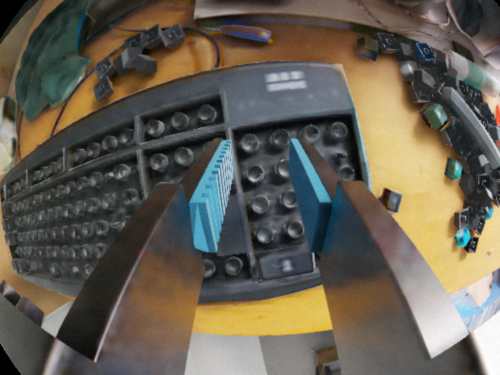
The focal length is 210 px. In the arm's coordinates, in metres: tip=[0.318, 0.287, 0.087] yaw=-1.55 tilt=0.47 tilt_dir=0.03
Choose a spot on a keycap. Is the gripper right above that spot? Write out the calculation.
Keycap: at (365, 49)
Spot straight below the gripper: (260, 162)
Offset right in the picture ≈ 0.085 m
Offset up in the picture ≈ 0.093 m
Picture right, in the arm's axes = (cos(yaw), sin(yaw)) = (cos(-1.55), sin(-1.55)) = (0.021, -1.000)
Picture up, in the arm's axes = (-sin(yaw), cos(yaw)) = (1.000, 0.021)
Move = offset right × picture right + offset up × picture up = 0.085 × (0.021, -1.000) + 0.093 × (1.000, 0.021) = (0.095, -0.083) m
New position = tip + move = (0.318, 0.287) + (0.095, -0.083) = (0.413, 0.204) m
Length of the move = √(0.095² + (-0.083)²) = 0.126 m
Lined up (within 0.02 m)? 0.126 ≥ 0.02, so no
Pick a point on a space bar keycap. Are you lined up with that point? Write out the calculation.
Space bar keycap: at (465, 111)
Spot straight below the gripper: (260, 162)
Offset right in the picture ≈ 0.173 m
Offset up in the picture ≈ 0.047 m
Picture right, in the arm's axes = (cos(yaw), sin(yaw)) = (cos(-1.55), sin(-1.55)) = (0.021, -1.000)
Picture up, in the arm's axes = (-sin(yaw), cos(yaw)) = (1.000, 0.021)
Move = offset right × picture right + offset up × picture up = 0.173 × (0.021, -1.000) + 0.047 × (1.000, 0.021) = (0.051, -0.172) m
New position = tip + move = (0.318, 0.287) + (0.051, -0.172) = (0.369, 0.115) m
Length of the move = √(0.051² + (-0.172)²) = 0.179 m
Lined up (within 0.02 m)? 0.179 ≥ 0.02, so no
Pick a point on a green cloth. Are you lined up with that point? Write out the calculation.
Green cloth: at (62, 77)
Spot straight below the gripper: (260, 162)
Offset right in the picture ≈ -0.208 m
Offset up in the picture ≈ 0.105 m
Picture right, in the arm's axes = (cos(yaw), sin(yaw)) = (cos(-1.55), sin(-1.55)) = (0.021, -1.000)
Picture up, in the arm's axes = (-sin(yaw), cos(yaw)) = (1.000, 0.021)
Move = offset right × picture right + offset up × picture up = -0.208 × (0.021, -1.000) + 0.105 × (1.000, 0.021) = (0.101, 0.210) m
New position = tip + move = (0.318, 0.287) + (0.101, 0.210) = (0.419, 0.497) m
Length of the move = √(0.101² + 0.210²) = 0.233 m
Lined up (within 0.02 m)? 0.233 ≥ 0.02, so no
